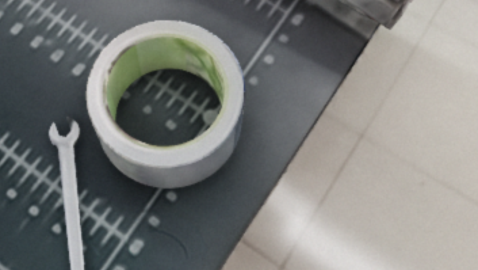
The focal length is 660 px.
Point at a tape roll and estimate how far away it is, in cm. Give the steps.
Pixel: (215, 143)
Opposite edges: (165, 20), (165, 188)
Size in pixels = 188 - 20 = 168 px
Actual size ~ 10.9 cm
Depth = focal length * actual size / size in pixels = 660 * 10.9 / 168 = 42.8 cm
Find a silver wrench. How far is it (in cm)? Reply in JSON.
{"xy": [61, 141], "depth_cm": 45.2}
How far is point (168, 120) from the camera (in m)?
0.46
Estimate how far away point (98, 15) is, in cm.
50.0
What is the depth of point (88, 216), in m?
0.43
